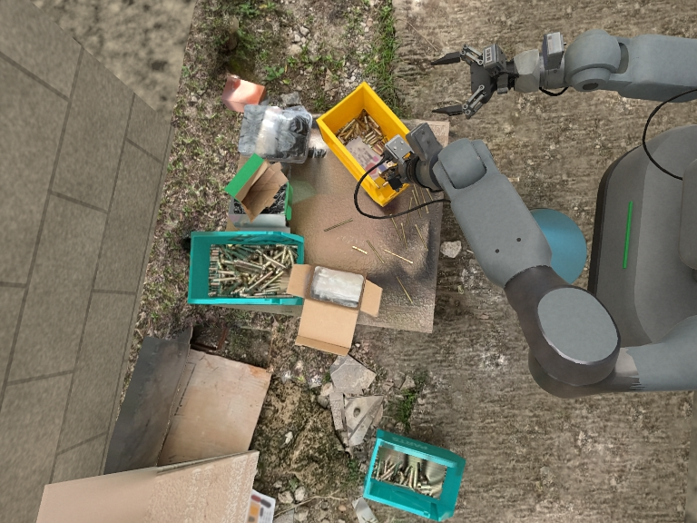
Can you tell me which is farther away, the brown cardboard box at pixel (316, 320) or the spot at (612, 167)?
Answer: Farther: the spot at (612, 167)
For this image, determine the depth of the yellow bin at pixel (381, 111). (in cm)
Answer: Somewhere near 99.3 cm.
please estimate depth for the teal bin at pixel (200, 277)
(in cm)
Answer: It's roughly 98.9 cm from the lens.
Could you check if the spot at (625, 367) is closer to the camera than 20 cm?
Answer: No
